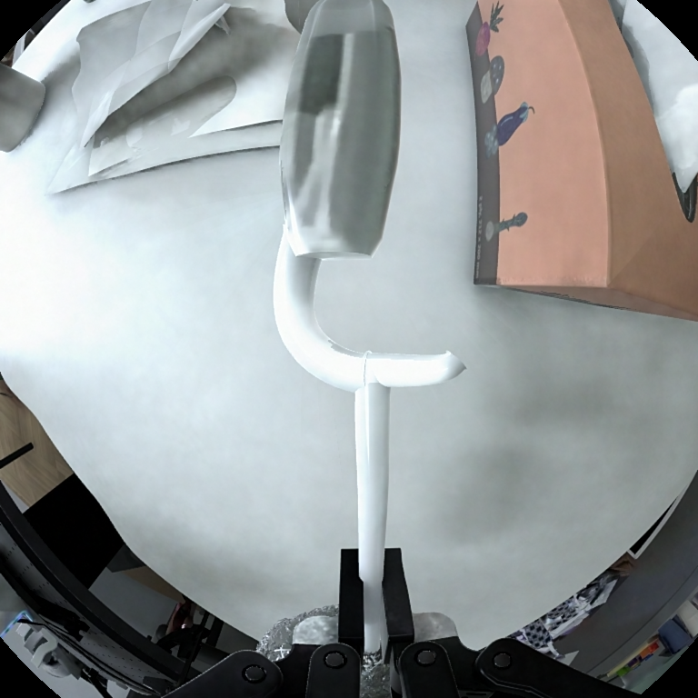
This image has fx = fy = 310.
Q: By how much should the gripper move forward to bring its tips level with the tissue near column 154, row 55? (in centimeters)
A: It's 6.8 centimeters.
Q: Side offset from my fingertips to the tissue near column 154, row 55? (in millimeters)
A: I'd say 135 millimeters to the left.
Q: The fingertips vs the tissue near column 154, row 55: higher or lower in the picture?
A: In the picture, the fingertips appear lower than the tissue near column 154, row 55.
